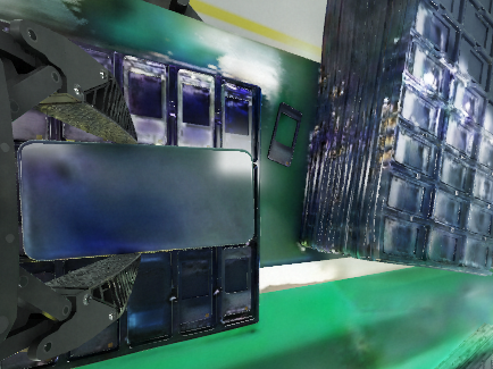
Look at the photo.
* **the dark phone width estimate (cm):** 7.7
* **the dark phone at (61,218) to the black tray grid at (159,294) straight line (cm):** 21.6
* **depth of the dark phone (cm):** 16.5
